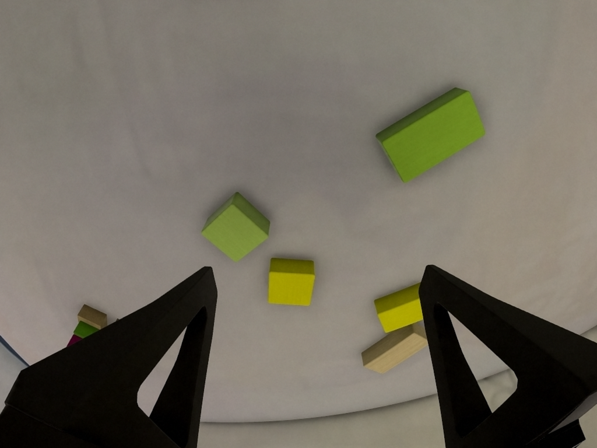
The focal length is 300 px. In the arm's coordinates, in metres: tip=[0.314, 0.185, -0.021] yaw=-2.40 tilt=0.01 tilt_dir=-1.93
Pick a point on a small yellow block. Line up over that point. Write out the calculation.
Small yellow block: at (294, 274)
Going straight down, the gripper lands at: (311, 194)
Offset right in the image: about -0.010 m
Offset up in the image: about -0.046 m
Image right, in the arm's axes = (cos(yaw), sin(yaw)) = (cos(-2.40), sin(-2.40)) = (-0.737, -0.675)
Image up, in the arm's axes = (-sin(yaw), cos(yaw)) = (0.675, -0.737)
Move = offset right * image right + offset up * image up = -0.010 * (-0.737, -0.675) + (-0.046) * (0.675, -0.737) = (-0.024, 0.041) m
New position = tip + move = (0.314, 0.185) + (-0.024, 0.041) = (0.290, 0.226) m
Distance to move = sqrt((-0.024)^2 + 0.041^2) = 0.048 m
Lined up to begin with (within 0.02 m)? 0.048 >= 0.02, so no
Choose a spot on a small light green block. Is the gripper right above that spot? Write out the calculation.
Small light green block: at (238, 234)
Going straight down, the gripper lands at: (311, 194)
Offset right in the image: about -0.040 m
Offset up in the image: about -0.016 m
Image right, in the arm's axes = (cos(yaw), sin(yaw)) = (cos(-2.40), sin(-2.40)) = (-0.737, -0.675)
Image up, in the arm's axes = (-sin(yaw), cos(yaw)) = (0.675, -0.737)
Move = offset right * image right + offset up * image up = -0.040 * (-0.737, -0.675) + (-0.016) * (0.675, -0.737) = (0.019, 0.039) m
New position = tip + move = (0.314, 0.185) + (0.019, 0.039) = (0.333, 0.224) m
Distance to move = sqrt(0.019^2 + 0.039^2) = 0.043 m
Lined up (within 0.02 m)? 0.043 >= 0.02, so no
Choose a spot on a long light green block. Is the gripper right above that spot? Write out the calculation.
Long light green block: at (411, 146)
Going straight down, the gripper lands at: (311, 194)
Offset right in the image: about 0.048 m
Offset up in the image: about 0.035 m
Image right, in the arm's axes = (cos(yaw), sin(yaw)) = (cos(-2.40), sin(-2.40)) = (-0.737, -0.675)
Image up, in the arm's axes = (-sin(yaw), cos(yaw)) = (0.675, -0.737)
Move = offset right * image right + offset up * image up = 0.048 * (-0.737, -0.675) + 0.035 * (0.675, -0.737) = (-0.012, -0.058) m
New position = tip + move = (0.314, 0.185) + (-0.012, -0.058) = (0.302, 0.127) m
Distance to move = sqrt((-0.012)^2 + (-0.058)^2) = 0.059 m
Lined up (within 0.02 m)? 0.059 >= 0.02, so no
